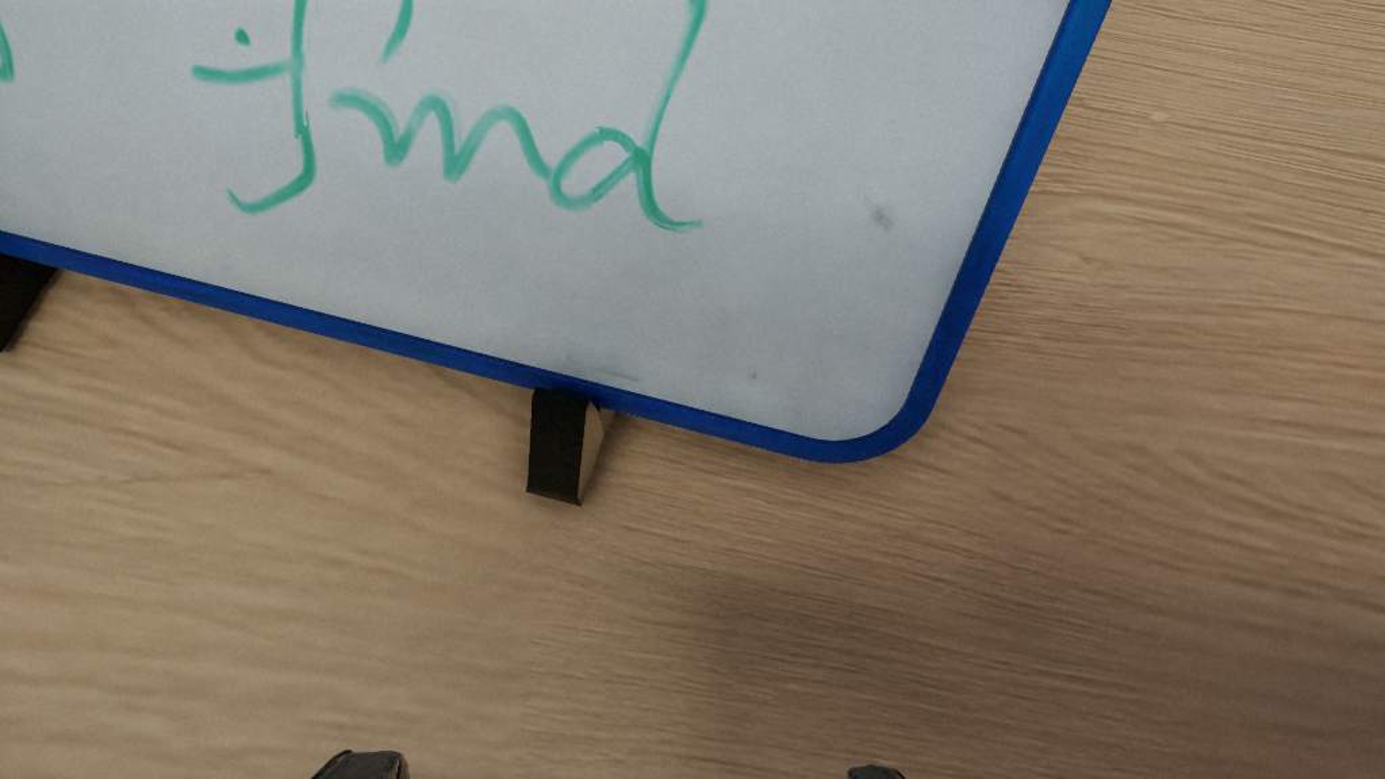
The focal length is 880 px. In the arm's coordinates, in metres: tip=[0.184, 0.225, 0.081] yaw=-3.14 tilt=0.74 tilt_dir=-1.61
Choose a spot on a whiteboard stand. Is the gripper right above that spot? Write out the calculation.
Whiteboard stand: at (571, 428)
Where the gripper would land: (639, 776)
Error right in the picture ~ -0.016 m
Error up in the picture ~ 0.067 m
Picture right, in the arm's axes = (cos(yaw), sin(yaw)) = (cos(-3.14), sin(-3.14)) = (-1.000, -0.002)
Picture up, in the arm's axes = (-sin(yaw), cos(yaw)) = (0.002, -1.000)
Move = error right * picture right + error up * picture up = -0.016 * (-1.000, -0.002) + 0.067 * (0.002, -1.000) = (0.016, -0.067) m
New position = tip + move = (0.184, 0.225) + (0.016, -0.067) = (0.200, 0.158) m
Length of the move = sqrt(0.016**2 + (-0.067)**2) = 0.069 m
Lined up (within 0.02 m)? 0.069 >= 0.02, so no
